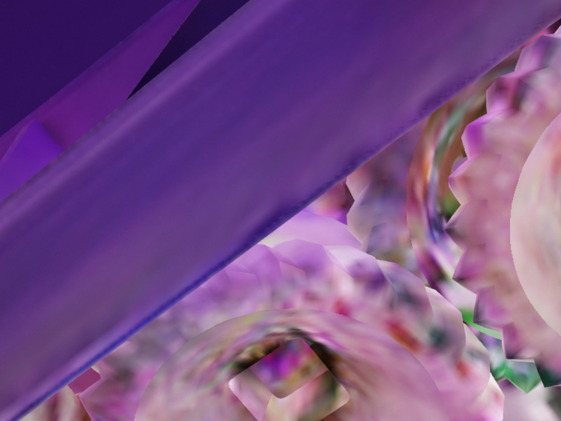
real distance the spot at pixel [559, 7] to the spot at pixel [302, 31] ... 0.025 metres
z offset the spot at pixel [266, 252] from the spot at pixel [279, 22] ... 0.046 metres
camera proximity the spot at pixel [10, 76] vs the spot at pixel [559, 7] ... the spot at pixel [559, 7]
